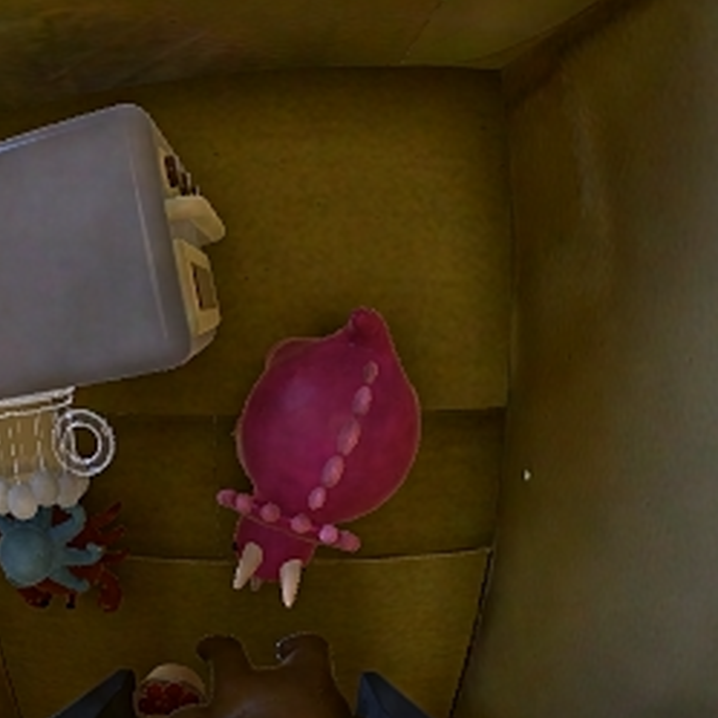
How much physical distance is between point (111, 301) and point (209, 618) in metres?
0.089

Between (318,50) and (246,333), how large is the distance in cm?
6.1

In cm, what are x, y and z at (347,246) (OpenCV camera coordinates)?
(-0.2, -2.3, 10.6)

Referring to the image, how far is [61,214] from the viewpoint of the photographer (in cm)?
6.2

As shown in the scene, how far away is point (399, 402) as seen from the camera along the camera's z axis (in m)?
0.087

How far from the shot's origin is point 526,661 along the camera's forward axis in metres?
0.102

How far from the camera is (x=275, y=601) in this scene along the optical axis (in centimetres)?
11.7

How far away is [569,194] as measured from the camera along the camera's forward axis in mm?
91

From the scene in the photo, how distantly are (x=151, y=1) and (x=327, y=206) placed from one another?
0.177ft

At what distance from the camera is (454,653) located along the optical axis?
0.419 ft

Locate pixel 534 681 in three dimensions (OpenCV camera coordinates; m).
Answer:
(0.042, 0.070, 0.096)

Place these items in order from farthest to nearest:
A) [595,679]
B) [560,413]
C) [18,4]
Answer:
[560,413] > [595,679] > [18,4]

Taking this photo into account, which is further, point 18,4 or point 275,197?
point 275,197

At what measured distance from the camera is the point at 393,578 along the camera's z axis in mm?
121

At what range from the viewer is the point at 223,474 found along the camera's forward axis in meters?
0.114

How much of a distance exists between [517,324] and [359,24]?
0.238 ft

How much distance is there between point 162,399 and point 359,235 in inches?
2.09

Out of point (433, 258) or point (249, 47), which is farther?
point (433, 258)

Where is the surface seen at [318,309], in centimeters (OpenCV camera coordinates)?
(-0.8, -1.0, 10.6)

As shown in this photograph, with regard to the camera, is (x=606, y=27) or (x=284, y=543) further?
(x=284, y=543)

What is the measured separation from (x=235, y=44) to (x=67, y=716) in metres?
0.124

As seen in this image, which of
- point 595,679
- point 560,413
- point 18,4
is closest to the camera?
point 18,4

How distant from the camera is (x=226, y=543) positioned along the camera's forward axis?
117mm
